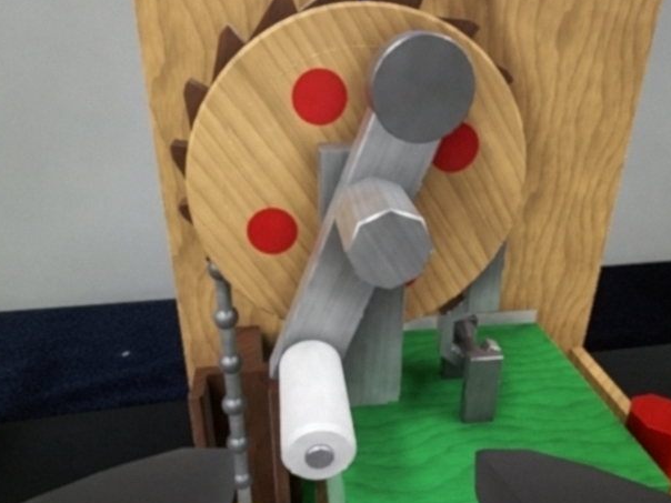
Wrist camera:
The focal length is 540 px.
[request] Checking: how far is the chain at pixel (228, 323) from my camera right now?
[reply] about 15.5 cm
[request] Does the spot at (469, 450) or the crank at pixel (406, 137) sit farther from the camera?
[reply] the spot at (469, 450)
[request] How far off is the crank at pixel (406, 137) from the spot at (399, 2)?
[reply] about 4.1 cm
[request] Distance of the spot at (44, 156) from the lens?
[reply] about 55.7 cm
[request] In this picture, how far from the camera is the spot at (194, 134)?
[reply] about 12.5 cm
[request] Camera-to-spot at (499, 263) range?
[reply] about 15.5 cm
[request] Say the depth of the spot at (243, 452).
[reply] about 17.6 cm
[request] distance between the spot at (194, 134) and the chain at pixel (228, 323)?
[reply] about 5.6 cm
